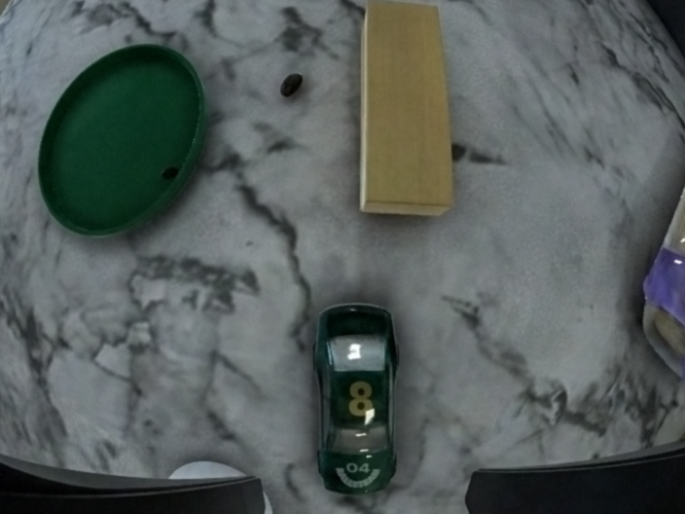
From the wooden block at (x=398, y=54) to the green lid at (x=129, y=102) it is 111 mm.
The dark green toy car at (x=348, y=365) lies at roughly 106 mm from the camera.
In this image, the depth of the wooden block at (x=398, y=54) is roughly 101 mm.
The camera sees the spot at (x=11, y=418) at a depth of 118 mm.
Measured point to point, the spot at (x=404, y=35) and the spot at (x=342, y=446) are 135 mm apart.
